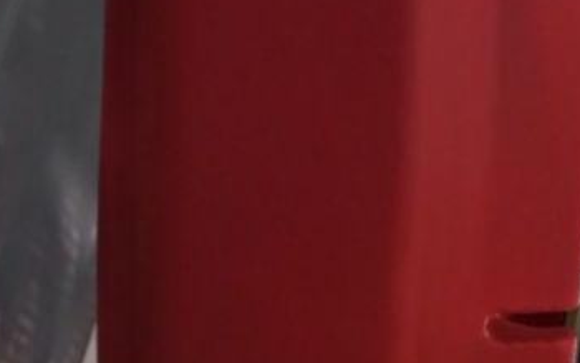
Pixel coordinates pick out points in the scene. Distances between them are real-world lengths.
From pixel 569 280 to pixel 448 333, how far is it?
0.014 meters

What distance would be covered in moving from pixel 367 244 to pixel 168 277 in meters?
0.019

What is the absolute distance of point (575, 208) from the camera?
0.126 meters

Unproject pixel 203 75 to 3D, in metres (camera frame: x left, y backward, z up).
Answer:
(0.008, -0.115, 0.009)

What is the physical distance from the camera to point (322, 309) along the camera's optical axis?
12.0cm

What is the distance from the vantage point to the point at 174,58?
0.115 meters

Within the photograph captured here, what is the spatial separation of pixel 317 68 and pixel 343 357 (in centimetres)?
2.8

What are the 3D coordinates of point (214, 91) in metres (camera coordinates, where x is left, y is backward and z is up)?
(0.007, -0.116, 0.008)

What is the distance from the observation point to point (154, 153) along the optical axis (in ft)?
0.385

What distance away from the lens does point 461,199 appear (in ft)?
0.396

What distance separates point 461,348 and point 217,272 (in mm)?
25

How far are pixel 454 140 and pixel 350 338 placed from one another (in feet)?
0.069

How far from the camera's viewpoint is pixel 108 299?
0.124m

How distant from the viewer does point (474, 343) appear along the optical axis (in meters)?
0.126

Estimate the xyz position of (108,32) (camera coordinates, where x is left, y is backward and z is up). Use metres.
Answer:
(0.016, -0.118, 0.013)

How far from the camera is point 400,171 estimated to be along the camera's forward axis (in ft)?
0.382

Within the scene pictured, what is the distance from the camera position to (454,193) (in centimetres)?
12.0
